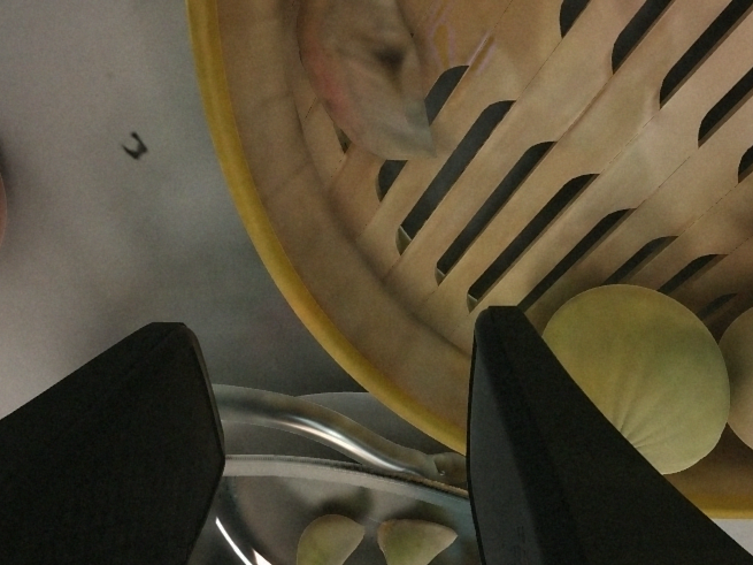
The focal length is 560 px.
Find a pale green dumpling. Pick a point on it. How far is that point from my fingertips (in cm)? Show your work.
Where the fingertips would meet: pixel (349, 382), depth ≈ 8.0 cm
Pale green dumpling: pixel (401, 541), depth ≈ 28.5 cm
Forward = object depth − fingertip depth = 28.5 − 8.0 = 20.5 cm
Right of the fingertips ≈ 0.1 cm
Down from the fingertips ≈ 10.0 cm
Total distance = √(forward² + right² + down²) = √(20.5² + 0.1² + 10.0²) = 22.8 cm
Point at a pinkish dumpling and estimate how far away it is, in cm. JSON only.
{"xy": [370, 76], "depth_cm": 13.0}
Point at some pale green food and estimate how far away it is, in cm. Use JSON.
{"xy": [319, 543], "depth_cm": 29.4}
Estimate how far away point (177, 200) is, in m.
0.207
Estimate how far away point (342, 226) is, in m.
0.166
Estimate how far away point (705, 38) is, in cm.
14.4
